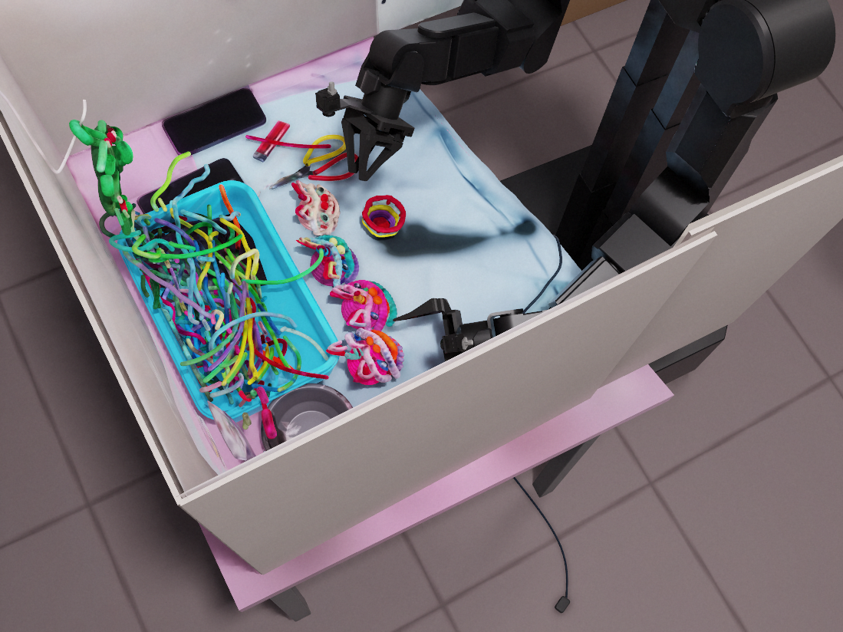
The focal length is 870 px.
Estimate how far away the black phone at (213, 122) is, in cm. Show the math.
Physical size ≈ 16.9 cm
Endpoints: (169, 140), (259, 104)
Size in pixels = √((259 - 169)² + (140 - 104)²) = 97 px
Distance from the camera = focal length · physical size / size in pixels = 870 · 16.9 / 97 = 151.6 cm
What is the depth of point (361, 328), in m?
1.374
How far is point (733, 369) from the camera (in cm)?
232.4
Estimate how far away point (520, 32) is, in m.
1.353
